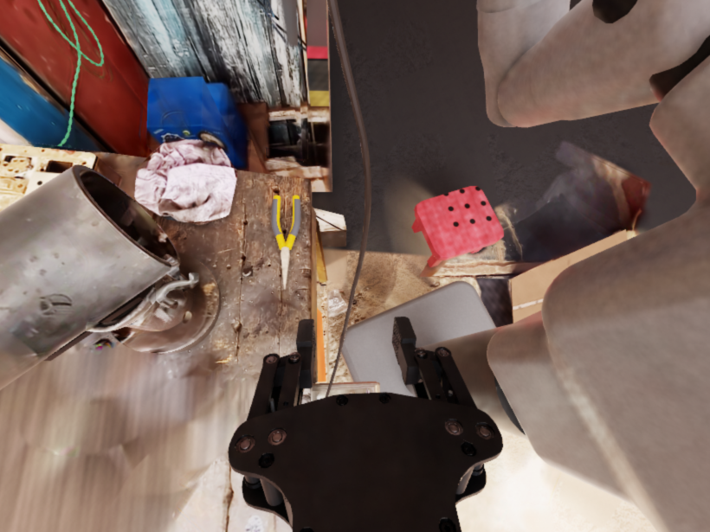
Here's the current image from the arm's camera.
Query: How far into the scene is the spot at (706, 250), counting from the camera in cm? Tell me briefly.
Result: Roughly 13.4 cm.
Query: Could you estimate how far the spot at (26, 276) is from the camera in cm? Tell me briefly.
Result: Depth: 22.2 cm.
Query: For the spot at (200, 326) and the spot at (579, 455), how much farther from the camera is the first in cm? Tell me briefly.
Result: The gap is 15.3 cm.
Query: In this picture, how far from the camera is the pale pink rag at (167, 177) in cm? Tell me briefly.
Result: Somewhere near 51.2 cm.
